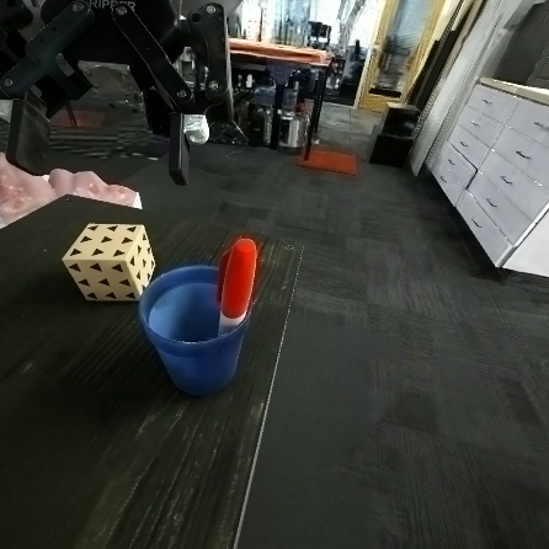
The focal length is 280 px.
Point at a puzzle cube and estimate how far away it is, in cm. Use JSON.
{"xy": [112, 251], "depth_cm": 26.1}
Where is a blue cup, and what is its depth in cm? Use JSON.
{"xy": [188, 339], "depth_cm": 25.7}
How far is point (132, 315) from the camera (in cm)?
28.0
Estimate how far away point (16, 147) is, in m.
0.16
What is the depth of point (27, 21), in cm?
17.1
